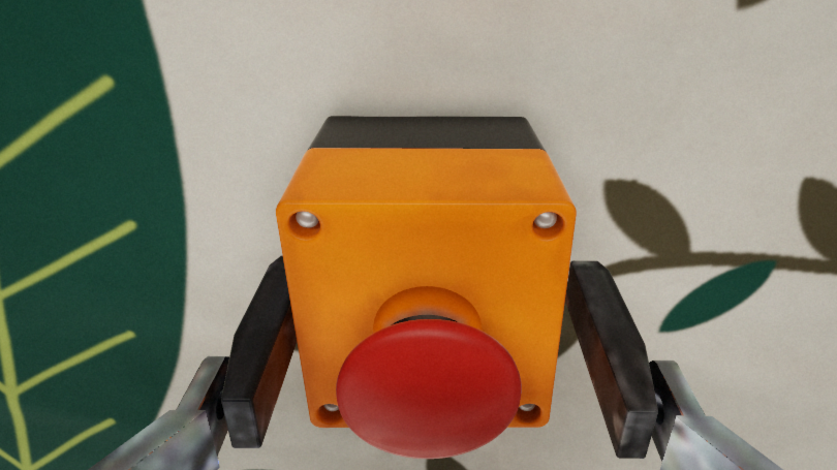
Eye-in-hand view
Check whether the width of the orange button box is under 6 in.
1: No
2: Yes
2
